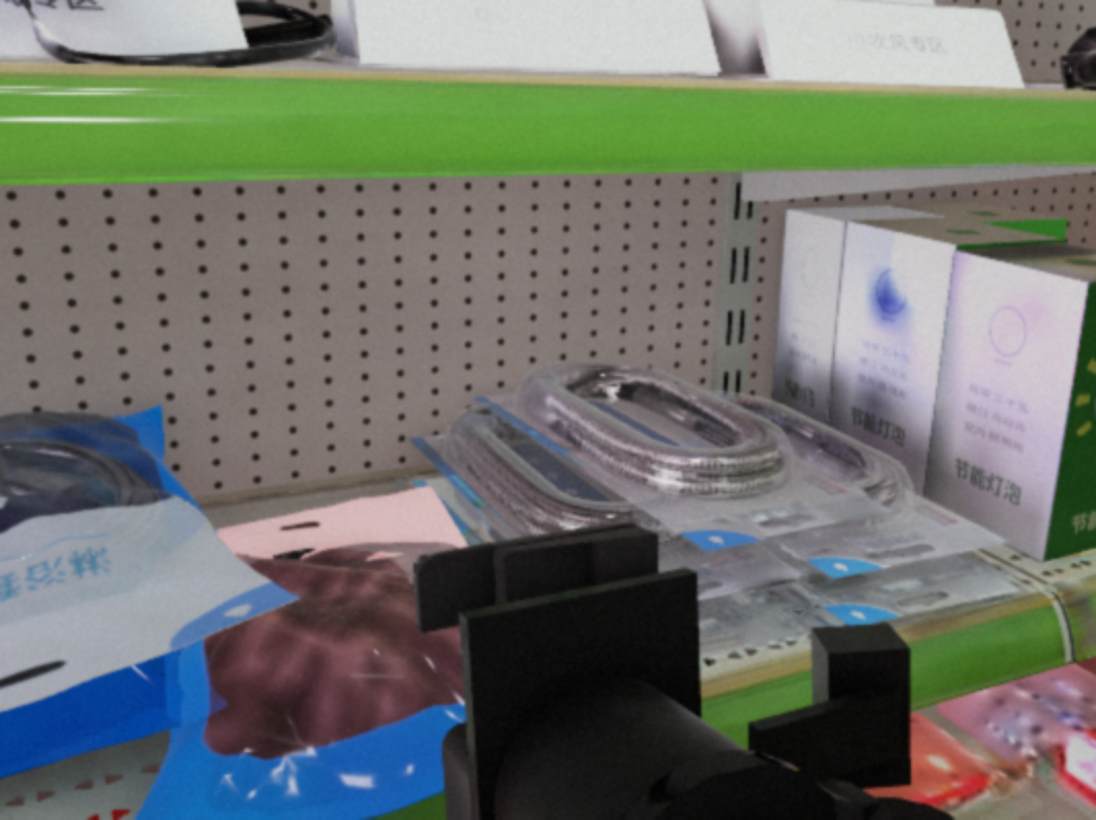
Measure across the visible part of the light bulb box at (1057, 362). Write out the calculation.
Physical size ≈ 20.1 cm
Edge pixels: (1024, 552), (1078, 246)
Size in the image = √((1078 − 1024)² + (552 − 246)²) = 311 px
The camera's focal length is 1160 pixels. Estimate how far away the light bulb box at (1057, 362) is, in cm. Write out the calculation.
Distance = focal length × physical size / size in the image = 1160 × 20.1 / 311 = 75.0 cm
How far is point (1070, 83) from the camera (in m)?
0.709
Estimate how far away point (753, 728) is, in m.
0.310
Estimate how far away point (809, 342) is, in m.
0.906
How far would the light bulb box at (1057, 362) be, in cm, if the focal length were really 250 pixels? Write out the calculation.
Distance = focal length × physical size / size in the image = 250 × 20.1 / 311 = 16.2 cm
